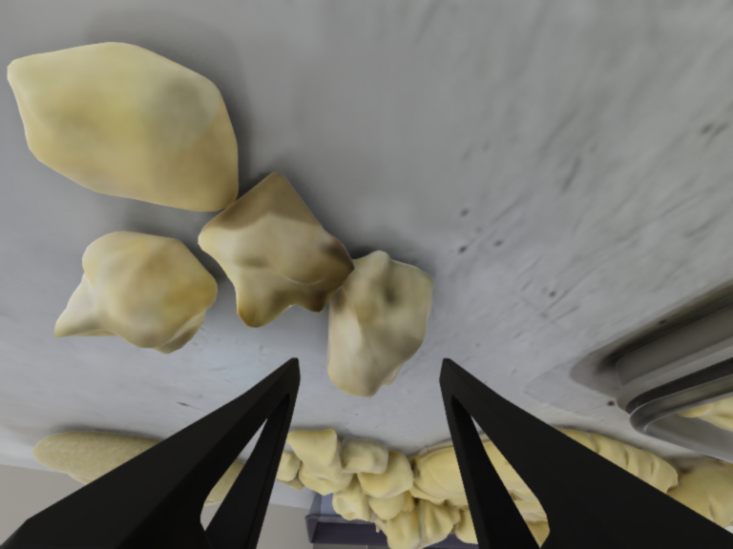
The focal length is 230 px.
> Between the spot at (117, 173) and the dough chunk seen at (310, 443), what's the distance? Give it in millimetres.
284
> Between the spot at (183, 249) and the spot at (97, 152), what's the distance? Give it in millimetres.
58
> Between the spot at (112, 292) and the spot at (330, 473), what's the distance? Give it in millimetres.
264
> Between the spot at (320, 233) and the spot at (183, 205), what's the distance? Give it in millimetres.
49
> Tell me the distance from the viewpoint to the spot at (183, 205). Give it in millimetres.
77
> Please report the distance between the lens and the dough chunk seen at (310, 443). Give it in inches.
9.9
